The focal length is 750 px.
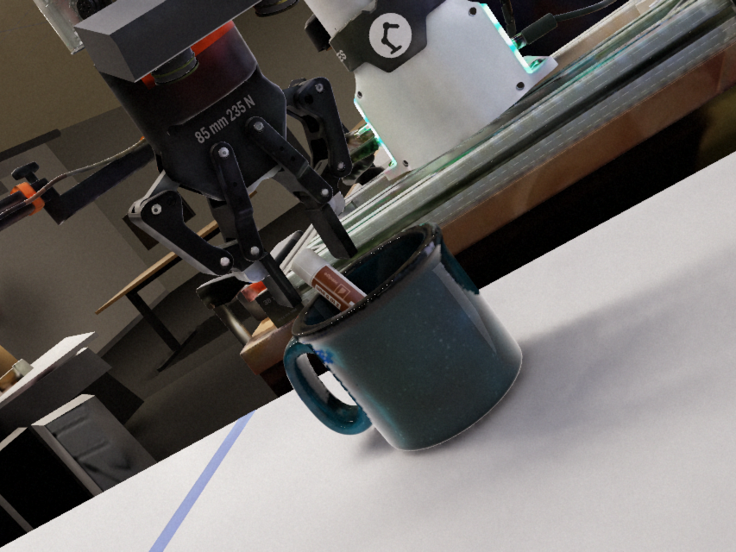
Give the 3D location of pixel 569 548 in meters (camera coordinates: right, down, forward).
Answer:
(0.074, 0.101, 0.280)

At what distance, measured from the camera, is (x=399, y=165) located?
0.71m

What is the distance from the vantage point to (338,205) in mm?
453

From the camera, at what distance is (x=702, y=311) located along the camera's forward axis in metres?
0.36

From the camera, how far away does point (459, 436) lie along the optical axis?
402mm

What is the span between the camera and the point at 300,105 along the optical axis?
0.43 metres

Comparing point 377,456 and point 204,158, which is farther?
point 377,456

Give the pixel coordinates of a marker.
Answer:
(317,278)

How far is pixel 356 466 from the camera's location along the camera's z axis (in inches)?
17.76

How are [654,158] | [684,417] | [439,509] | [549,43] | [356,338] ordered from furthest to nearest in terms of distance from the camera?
[549,43] → [654,158] → [356,338] → [439,509] → [684,417]

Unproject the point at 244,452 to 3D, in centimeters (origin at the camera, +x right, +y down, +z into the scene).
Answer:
(-10.0, 14.3, 60.4)

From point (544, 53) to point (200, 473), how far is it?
2.006 ft

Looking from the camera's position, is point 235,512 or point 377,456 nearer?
point 377,456

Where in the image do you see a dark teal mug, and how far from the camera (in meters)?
(454, 347), 0.393 meters

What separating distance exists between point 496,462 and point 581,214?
1.139ft

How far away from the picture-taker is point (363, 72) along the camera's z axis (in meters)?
0.67

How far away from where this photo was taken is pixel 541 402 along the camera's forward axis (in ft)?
1.25

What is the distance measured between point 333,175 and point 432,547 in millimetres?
219

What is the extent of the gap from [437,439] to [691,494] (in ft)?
0.52
